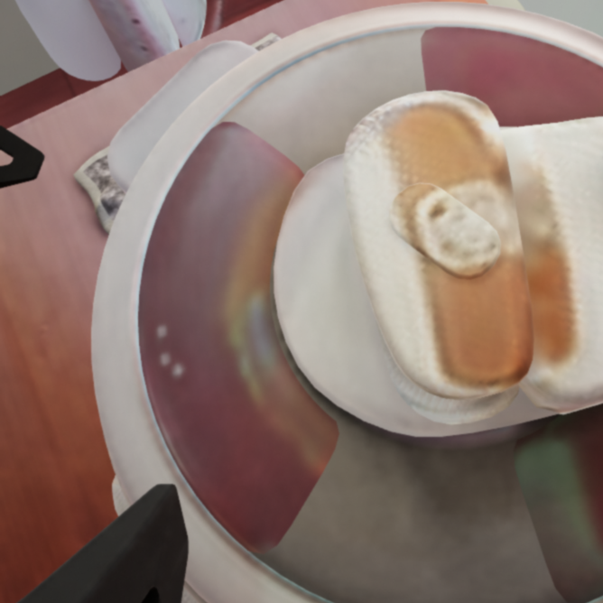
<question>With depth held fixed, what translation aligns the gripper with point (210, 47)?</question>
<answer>Left: 7.8 centimetres / up: 2.3 centimetres</answer>
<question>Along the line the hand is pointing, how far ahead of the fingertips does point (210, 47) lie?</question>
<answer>26.4 centimetres</answer>
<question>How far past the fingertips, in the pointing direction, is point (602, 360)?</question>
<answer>8.5 centimetres</answer>
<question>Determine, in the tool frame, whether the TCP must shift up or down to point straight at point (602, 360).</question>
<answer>Down</answer>
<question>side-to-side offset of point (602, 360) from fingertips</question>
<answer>Right: 6.2 centimetres</answer>
